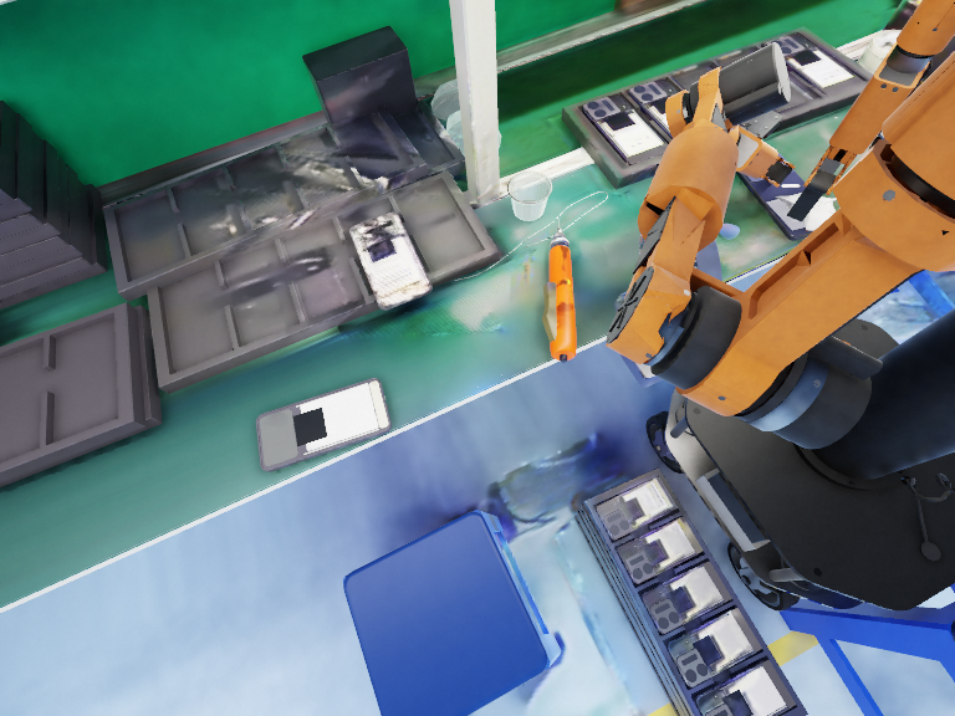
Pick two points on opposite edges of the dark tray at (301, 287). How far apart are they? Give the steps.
Actual span ≈ 48.8 cm
Edges: (153, 342), (474, 212)
Span in the image = √((474 - 153)² + (342 - 212)²) = 346 px
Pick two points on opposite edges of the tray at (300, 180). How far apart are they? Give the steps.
Actual span ≈ 48.8 cm
Edges: (112, 257), (403, 134)
Span in the image = √((403 - 112)² + (257 - 134)²) = 316 px
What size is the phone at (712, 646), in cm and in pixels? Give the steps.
Actual span ≈ 16.6 cm
Edges: (676, 667), (749, 627)
Span in the image = √((749 - 676)² + (667 - 627)²) = 83 px
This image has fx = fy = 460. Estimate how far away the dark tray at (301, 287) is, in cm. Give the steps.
Distance from the camera = focal length × actual span / span in the image = 460 × 48.8 / 346 = 64.9 cm
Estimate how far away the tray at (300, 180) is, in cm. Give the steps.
Distance from the camera = focal length × actual span / span in the image = 460 × 48.8 / 316 = 71.0 cm
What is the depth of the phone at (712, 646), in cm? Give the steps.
Distance from the camera = focal length × actual span / span in the image = 460 × 16.6 / 83 = 92.0 cm
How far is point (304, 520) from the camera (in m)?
1.23
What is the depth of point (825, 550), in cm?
76.3
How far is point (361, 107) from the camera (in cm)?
79.9
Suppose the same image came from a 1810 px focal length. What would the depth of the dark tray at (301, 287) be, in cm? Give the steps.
Distance from the camera = focal length × actual span / span in the image = 1810 × 48.8 / 346 = 255.3 cm
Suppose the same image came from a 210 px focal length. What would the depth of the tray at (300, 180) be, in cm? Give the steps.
Distance from the camera = focal length × actual span / span in the image = 210 × 48.8 / 316 = 32.4 cm
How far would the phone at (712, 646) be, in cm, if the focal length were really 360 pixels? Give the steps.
Distance from the camera = focal length × actual span / span in the image = 360 × 16.6 / 83 = 72.0 cm
